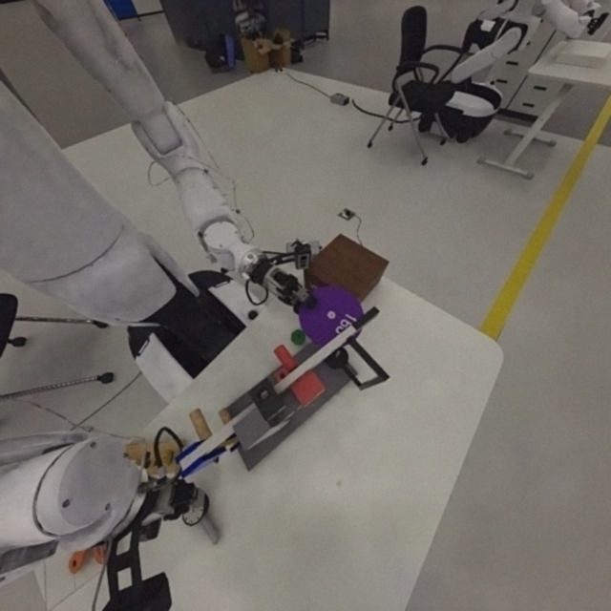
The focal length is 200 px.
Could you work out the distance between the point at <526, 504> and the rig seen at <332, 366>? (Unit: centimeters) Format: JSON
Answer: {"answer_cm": 124.6}
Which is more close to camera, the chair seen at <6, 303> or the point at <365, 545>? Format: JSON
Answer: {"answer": "point at <365, 545>"}
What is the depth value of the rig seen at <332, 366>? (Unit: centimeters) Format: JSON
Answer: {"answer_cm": 45.4}
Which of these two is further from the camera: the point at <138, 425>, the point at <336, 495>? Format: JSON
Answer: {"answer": "point at <138, 425>"}
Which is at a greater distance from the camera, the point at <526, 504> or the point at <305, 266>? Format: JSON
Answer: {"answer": "point at <526, 504>"}
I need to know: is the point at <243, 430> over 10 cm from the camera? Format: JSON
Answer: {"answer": true}
